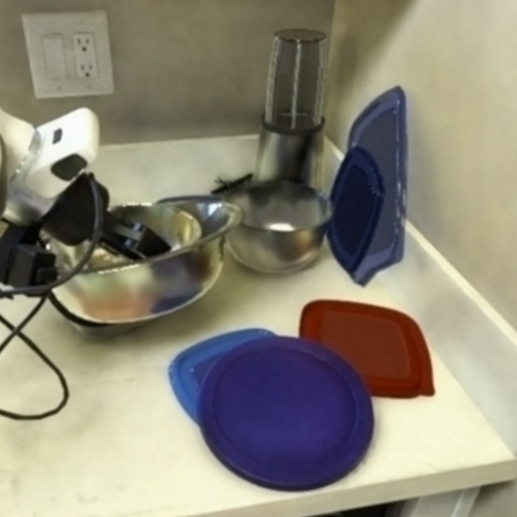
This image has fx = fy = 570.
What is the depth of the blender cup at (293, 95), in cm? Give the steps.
Actual size ≈ 16.1 cm
Edge pixels: (292, 136), (295, 28)
Size in pixels = √((295 - 292)² + (136 - 28)²) = 108 px
Depth = focal length · actual size / size in pixels = 570 · 16.1 / 108 = 85.0 cm
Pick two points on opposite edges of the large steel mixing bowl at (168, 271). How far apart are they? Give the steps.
Actual size ≈ 22.6 cm
Edge pixels: (92, 320), (235, 206)
Size in pixels = √((235 - 92)² + (320 - 206)²) = 183 px
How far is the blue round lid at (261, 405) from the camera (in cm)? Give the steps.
Actual size ≈ 18.7 cm
Edge pixels: (201, 385), (371, 442)
Size in pixels = √((371 - 201)² + (442 - 385)²) = 179 px
Depth = focal length · actual size / size in pixels = 570 · 18.7 / 179 = 59.5 cm
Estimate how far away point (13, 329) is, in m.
0.540
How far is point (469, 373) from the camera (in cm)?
64.8
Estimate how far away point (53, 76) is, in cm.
90.1
